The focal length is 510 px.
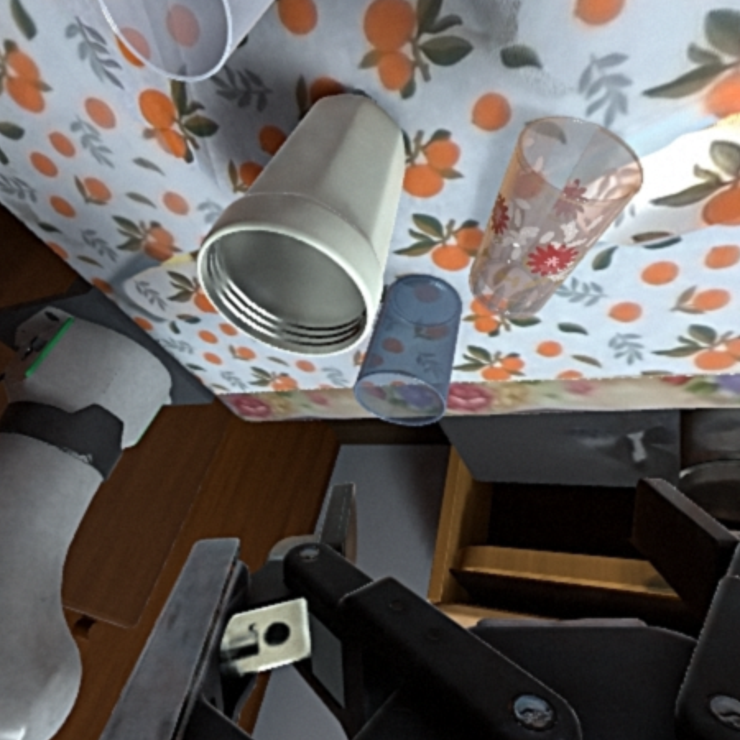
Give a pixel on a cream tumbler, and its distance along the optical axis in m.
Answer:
(267, 252), 0.292 m

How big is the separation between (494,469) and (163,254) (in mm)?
1097

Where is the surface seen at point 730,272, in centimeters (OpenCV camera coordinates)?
(23.0, -6.2, 32.9)

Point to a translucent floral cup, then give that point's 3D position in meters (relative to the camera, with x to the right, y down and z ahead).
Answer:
[581, 178], at (0.122, -0.111, 0.298)

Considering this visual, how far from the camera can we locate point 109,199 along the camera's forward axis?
410 millimetres

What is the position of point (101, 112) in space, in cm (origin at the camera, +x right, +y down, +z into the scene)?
(-18.3, -17.4, 34.5)

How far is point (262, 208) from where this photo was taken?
216mm

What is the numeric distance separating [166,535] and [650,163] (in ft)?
3.840

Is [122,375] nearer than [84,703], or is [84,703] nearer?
[122,375]

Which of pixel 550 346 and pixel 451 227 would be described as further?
pixel 550 346

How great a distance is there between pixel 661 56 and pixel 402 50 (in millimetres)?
126

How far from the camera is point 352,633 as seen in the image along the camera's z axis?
0.089m

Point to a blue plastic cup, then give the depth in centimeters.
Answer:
[398,385], 40.8 centimeters

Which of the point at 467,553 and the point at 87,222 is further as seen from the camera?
the point at 467,553

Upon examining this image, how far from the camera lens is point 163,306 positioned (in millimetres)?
514

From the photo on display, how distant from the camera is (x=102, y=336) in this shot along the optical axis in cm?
53.9

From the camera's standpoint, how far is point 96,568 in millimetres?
998

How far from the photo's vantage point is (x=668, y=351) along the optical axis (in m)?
0.397

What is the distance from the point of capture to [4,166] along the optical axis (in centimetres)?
40.9

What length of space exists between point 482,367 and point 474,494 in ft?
4.278
